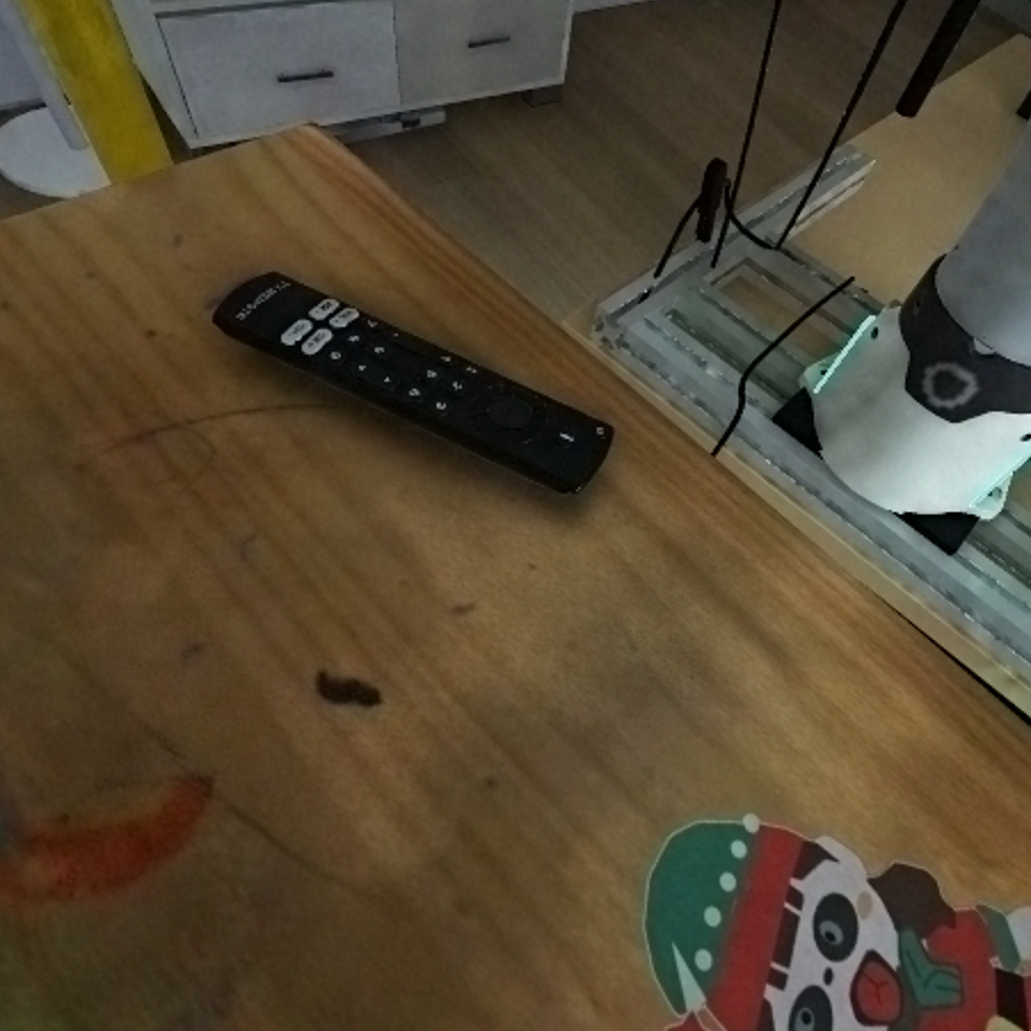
Along whichever side is longest, how long is the black remote control? (in millimeters) Tell me briefly.
Answer: Maybe 158 millimetres.
